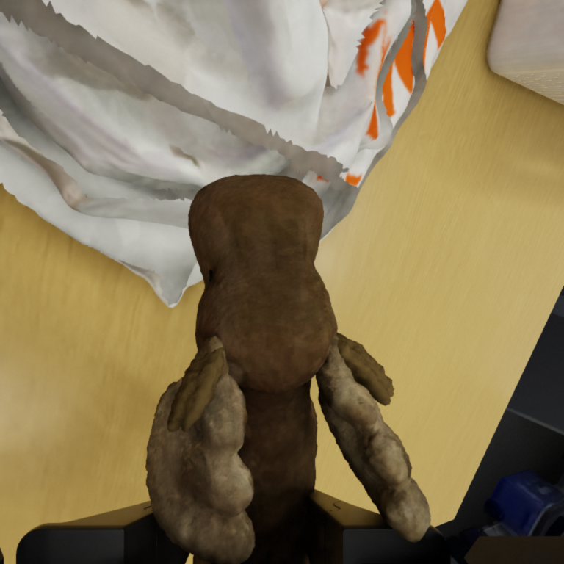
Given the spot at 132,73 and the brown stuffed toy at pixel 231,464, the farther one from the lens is the spot at 132,73.
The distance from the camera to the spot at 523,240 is 452 millimeters.
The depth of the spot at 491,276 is 445 millimeters.
